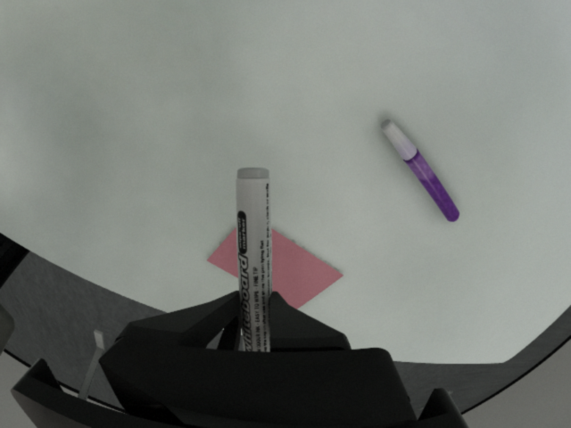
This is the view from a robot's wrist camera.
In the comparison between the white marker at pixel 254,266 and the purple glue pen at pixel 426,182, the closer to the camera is the white marker.
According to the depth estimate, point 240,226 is one hundred twenty-one millimetres from the camera.
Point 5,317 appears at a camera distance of two hundred forty-two millimetres.
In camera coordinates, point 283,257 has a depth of two hundred seventy millimetres.
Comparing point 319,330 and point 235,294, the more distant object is point 235,294.
